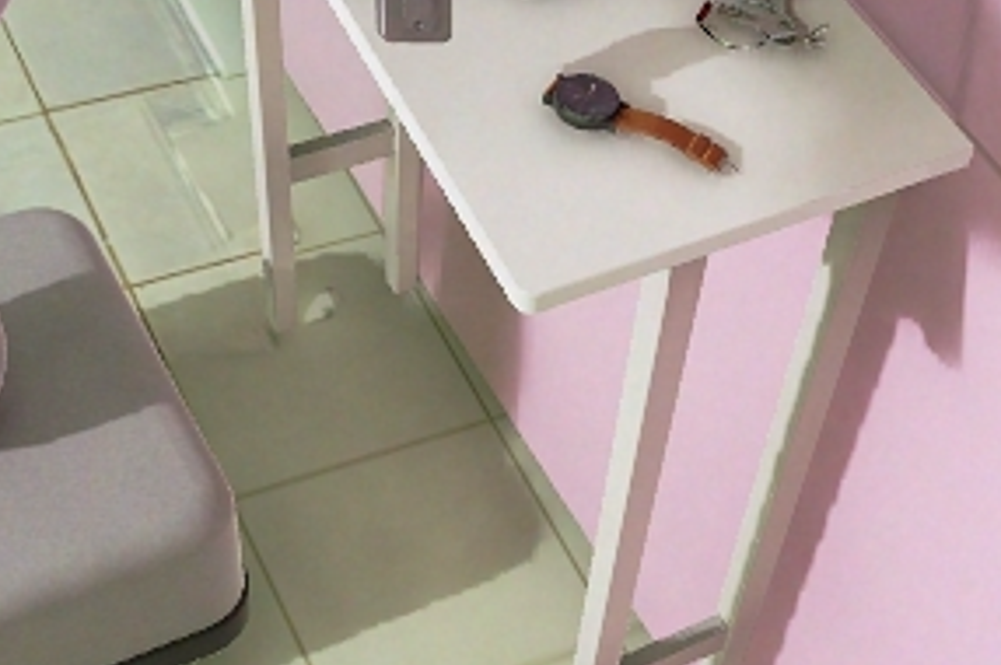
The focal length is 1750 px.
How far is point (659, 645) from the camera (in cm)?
166.7
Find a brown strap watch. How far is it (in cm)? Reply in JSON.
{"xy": [589, 89], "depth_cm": 110.3}
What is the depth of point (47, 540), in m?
1.62
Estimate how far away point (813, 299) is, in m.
1.33
